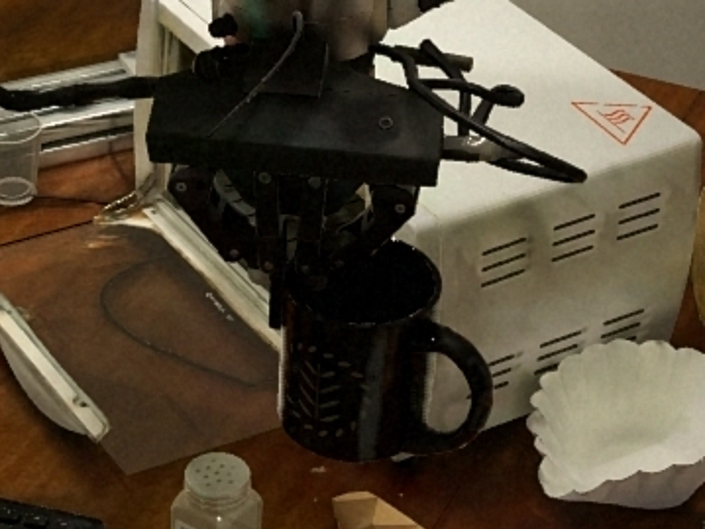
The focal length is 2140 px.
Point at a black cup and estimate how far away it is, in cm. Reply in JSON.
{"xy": [395, 339], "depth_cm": 110.6}
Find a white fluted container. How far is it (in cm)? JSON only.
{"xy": [611, 443], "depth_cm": 145.1}
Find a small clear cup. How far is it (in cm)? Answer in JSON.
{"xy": [10, 166], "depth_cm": 167.3}
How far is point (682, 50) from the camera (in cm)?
291.6
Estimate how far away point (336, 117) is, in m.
0.971
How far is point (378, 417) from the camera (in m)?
1.140
